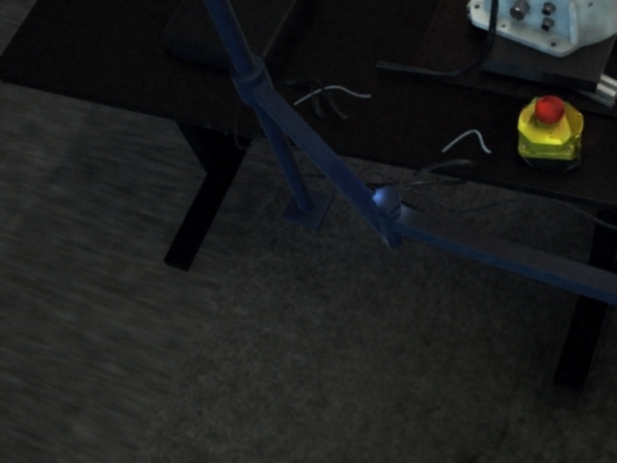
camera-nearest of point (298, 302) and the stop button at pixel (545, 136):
the stop button at pixel (545, 136)
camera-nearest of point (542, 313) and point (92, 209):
point (542, 313)
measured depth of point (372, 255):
2.02 meters
